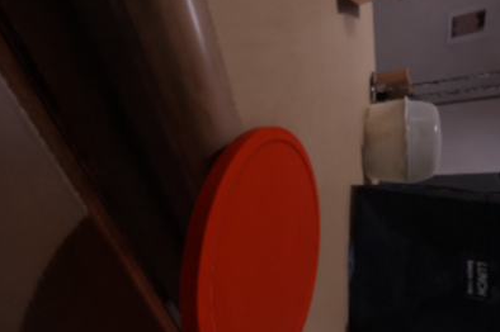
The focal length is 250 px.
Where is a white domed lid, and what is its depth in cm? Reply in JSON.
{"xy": [423, 155], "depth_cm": 50.6}
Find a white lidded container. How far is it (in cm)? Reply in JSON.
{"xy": [392, 157], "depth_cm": 53.2}
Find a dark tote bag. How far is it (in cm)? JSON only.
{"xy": [406, 265], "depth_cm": 36.7}
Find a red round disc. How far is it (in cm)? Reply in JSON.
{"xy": [258, 259], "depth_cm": 13.5}
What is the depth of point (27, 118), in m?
0.121
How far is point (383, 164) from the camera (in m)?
0.549
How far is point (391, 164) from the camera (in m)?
0.540
